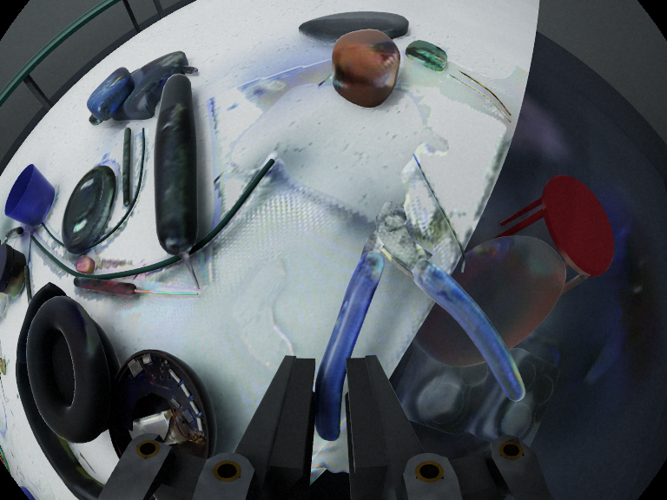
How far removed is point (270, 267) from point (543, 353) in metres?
1.150

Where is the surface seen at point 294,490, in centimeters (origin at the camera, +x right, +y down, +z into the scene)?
(-1.0, 6.2, 4.9)

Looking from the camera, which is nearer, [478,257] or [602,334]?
[478,257]

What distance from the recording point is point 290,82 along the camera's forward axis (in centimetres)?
22.8

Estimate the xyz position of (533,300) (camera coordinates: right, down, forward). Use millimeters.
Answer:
(449, 114, 487)

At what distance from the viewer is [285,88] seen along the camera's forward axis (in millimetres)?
223

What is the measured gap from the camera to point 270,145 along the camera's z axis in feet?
0.644

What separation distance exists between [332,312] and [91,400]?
148 mm

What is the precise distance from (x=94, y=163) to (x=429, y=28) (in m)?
0.474

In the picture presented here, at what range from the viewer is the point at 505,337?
450 millimetres

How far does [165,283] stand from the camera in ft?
0.515

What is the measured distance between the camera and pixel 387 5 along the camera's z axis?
324mm

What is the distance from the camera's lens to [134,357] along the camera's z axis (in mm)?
111

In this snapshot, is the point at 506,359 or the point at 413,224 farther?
the point at 413,224

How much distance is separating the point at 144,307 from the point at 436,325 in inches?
17.84

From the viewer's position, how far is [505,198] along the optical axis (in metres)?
1.043

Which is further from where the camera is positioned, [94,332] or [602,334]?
[602,334]
